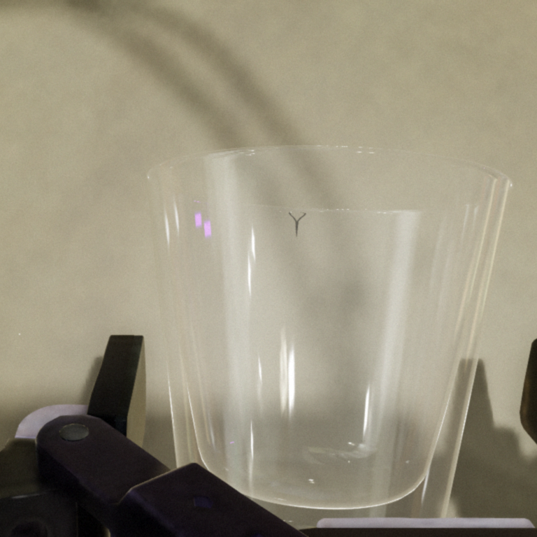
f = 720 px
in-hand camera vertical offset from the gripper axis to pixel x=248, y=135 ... up: 4.5 centimeters
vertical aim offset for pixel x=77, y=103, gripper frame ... up: 5.3 centimeters
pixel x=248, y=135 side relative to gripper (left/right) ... left
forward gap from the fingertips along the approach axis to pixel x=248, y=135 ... 4.3 centimeters
